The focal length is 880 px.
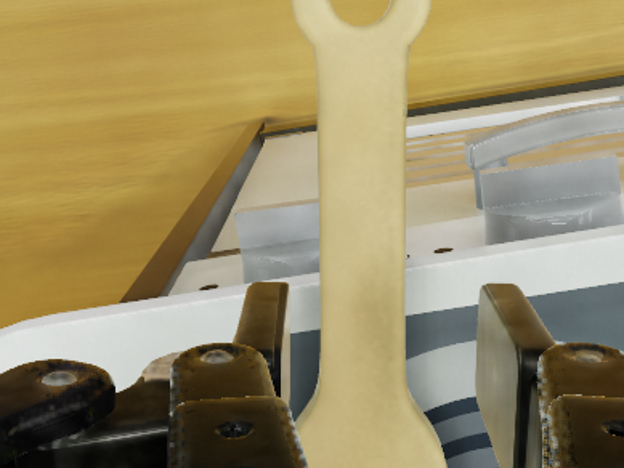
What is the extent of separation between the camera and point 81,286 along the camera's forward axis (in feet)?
2.396

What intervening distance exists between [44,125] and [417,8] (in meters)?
0.577

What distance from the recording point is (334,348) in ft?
0.623

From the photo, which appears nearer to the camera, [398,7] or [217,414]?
[217,414]

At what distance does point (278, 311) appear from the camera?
0.136 metres

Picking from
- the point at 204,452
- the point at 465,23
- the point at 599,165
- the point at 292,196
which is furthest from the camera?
the point at 465,23

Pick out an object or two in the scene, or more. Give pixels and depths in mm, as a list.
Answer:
- wooden utensil (380, 444): 195 mm

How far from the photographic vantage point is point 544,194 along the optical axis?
0.805 feet

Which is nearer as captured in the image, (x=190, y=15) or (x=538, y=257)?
(x=538, y=257)

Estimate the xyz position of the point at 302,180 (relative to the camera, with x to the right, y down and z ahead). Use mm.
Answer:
(-5, -26, 433)

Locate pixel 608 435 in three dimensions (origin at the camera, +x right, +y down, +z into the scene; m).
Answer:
(0.027, 0.018, 0.078)

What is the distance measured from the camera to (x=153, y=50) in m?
0.685

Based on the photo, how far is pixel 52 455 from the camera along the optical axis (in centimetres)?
10.1

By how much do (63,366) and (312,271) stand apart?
0.131 meters

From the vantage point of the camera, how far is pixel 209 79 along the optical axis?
689 millimetres

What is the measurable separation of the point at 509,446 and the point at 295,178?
0.324m

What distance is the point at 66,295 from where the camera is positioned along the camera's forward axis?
73.2cm

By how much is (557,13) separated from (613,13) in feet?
0.143
